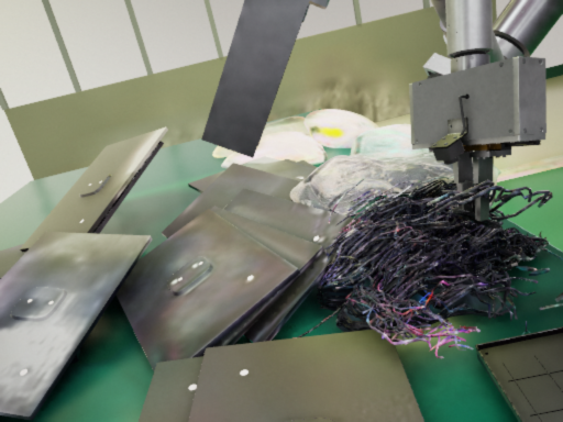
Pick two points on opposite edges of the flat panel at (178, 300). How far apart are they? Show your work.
Real size ≈ 24.8 cm
Edges: (136, 336), (252, 238)
Size in the image = √((252 - 136)² + (336 - 238)²) = 152 px
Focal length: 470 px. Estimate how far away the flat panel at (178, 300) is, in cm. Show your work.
Depth = focal length · real size / size in the image = 470 · 24.8 / 152 = 76.7 cm
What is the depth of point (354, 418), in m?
0.490
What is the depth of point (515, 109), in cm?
47.0
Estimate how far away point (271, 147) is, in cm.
164.0
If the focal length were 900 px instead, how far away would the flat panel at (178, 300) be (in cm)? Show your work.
Depth = focal length · real size / size in the image = 900 · 24.8 / 152 = 146.8 cm
